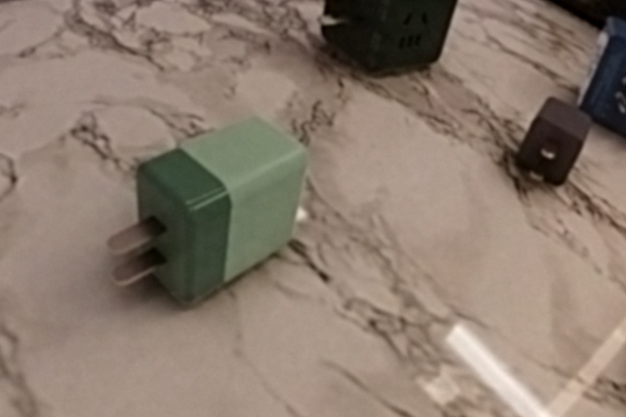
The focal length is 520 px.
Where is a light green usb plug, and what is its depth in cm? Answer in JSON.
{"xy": [226, 207], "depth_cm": 13.2}
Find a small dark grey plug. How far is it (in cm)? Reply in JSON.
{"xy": [552, 143], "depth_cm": 21.4}
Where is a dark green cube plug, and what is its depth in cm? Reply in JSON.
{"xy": [398, 7], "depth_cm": 25.5}
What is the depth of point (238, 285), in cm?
15.9
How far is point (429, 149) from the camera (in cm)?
23.4
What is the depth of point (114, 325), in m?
0.141
